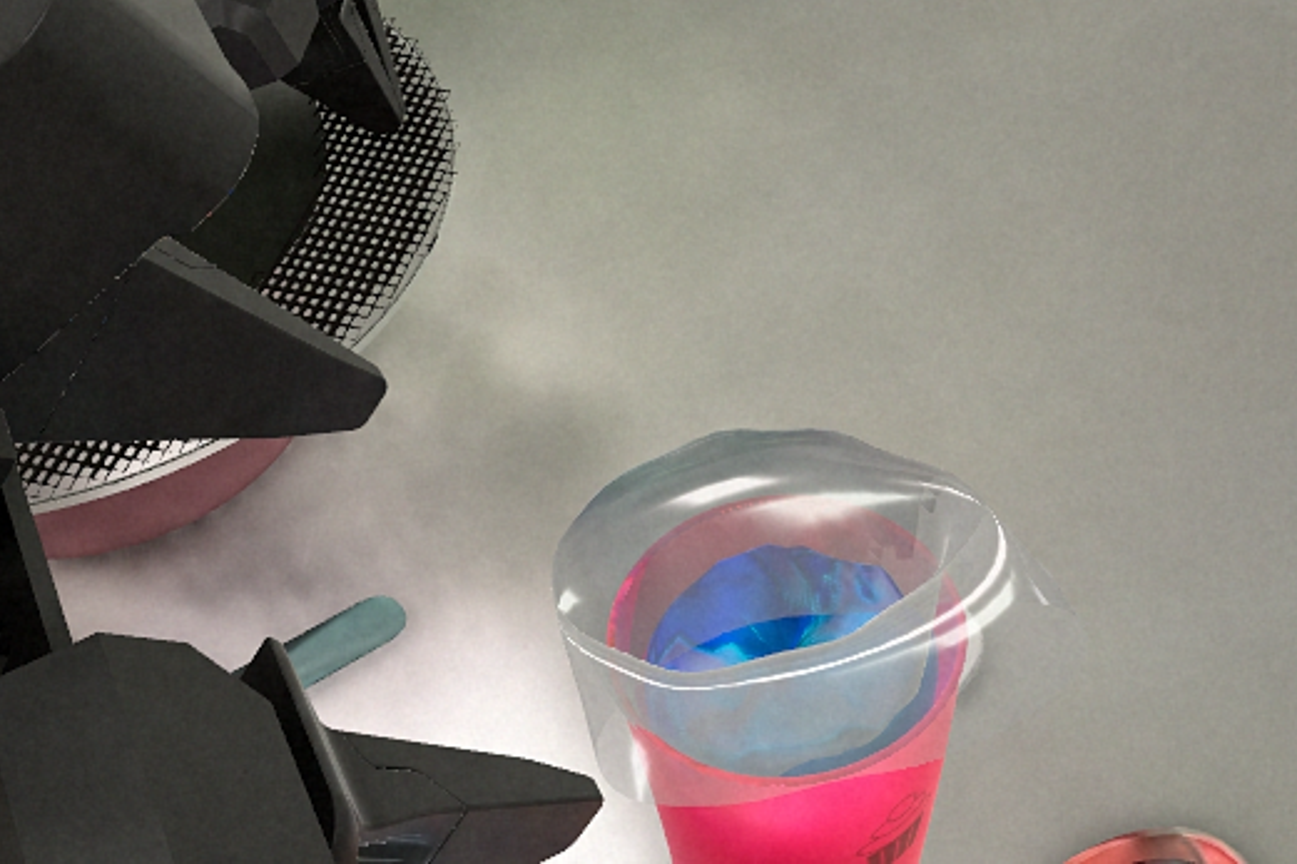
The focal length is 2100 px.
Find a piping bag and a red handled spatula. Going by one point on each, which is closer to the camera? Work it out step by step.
Piping bag: at (680, 566), depth ≈ 48.1 cm
Red handled spatula: at (379, 626), depth ≈ 67.9 cm
Depths: 48.1 < 67.9
Answer: piping bag
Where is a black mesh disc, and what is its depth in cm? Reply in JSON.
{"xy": [285, 215], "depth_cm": 68.5}
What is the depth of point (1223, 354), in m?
0.749
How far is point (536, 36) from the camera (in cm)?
91.6
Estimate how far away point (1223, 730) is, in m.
0.633
